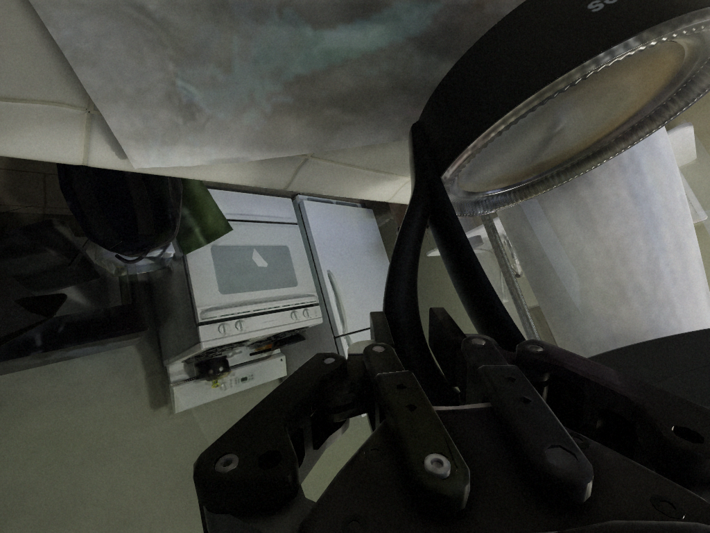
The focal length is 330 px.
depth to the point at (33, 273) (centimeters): 137
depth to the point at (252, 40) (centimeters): 17
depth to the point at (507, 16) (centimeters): 14
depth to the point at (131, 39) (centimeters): 16
